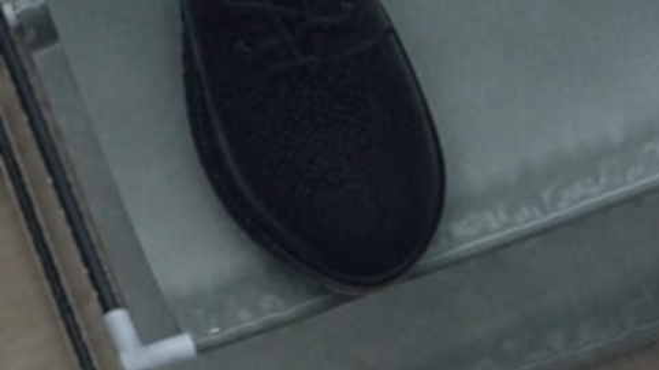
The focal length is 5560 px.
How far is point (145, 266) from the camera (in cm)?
265.5
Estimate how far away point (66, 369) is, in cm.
264.3
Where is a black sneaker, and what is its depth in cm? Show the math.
Position in the image: (282, 163)
Opposite edges: (195, 150), (440, 141)
Size in the image = √((440 - 195)² + (150 - 141)²) = 245 px
Real size ≈ 10.9 cm
Distance from the camera = focal length · real size / size in the image = 5560 · 10.9 / 245 = 247.4 cm
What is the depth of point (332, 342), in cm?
264.6
